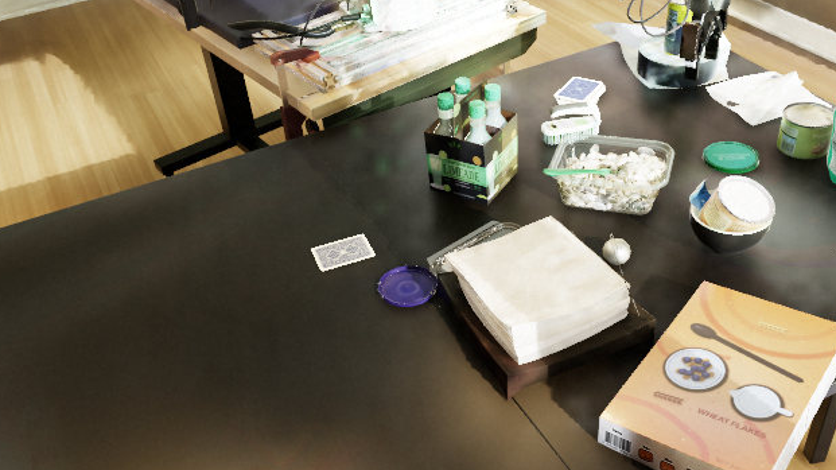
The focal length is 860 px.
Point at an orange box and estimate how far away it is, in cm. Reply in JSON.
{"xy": [719, 411], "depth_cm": 97.8}
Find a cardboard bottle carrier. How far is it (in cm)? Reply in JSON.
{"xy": [471, 164], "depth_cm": 137.5}
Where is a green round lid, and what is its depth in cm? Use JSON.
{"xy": [739, 158], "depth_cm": 144.8}
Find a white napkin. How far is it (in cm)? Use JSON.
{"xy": [762, 90], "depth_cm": 161.3}
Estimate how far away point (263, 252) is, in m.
1.361
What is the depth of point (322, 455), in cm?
103.9
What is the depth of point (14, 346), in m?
1.235
